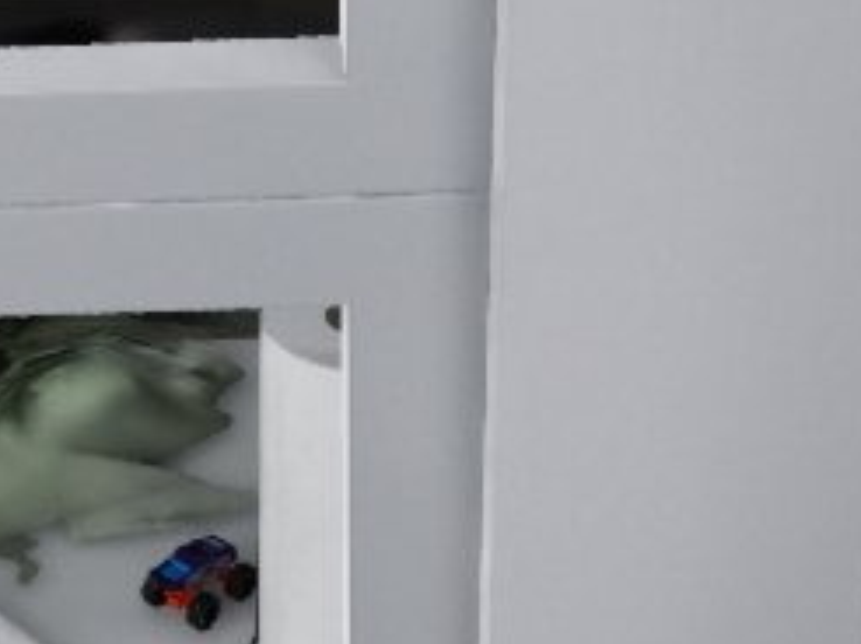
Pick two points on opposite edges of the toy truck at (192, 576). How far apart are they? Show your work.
Physical span ~ 5.0 cm
Edges: (174, 553), (220, 611)
Span in pixels = sqrt((220 - 174)**2 + (611 - 553)**2) = 74 px
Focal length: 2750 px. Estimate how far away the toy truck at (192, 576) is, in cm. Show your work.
Depth = focal length * physical span / span in pixels = 2750 * 5.0 / 74 = 185.8 cm
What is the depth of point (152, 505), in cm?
197.2
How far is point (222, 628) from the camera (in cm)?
186.3
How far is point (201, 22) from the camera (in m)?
2.53
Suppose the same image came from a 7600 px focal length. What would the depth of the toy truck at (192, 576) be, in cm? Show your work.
Depth = focal length * physical span / span in pixels = 7600 * 5.0 / 74 = 513.5 cm
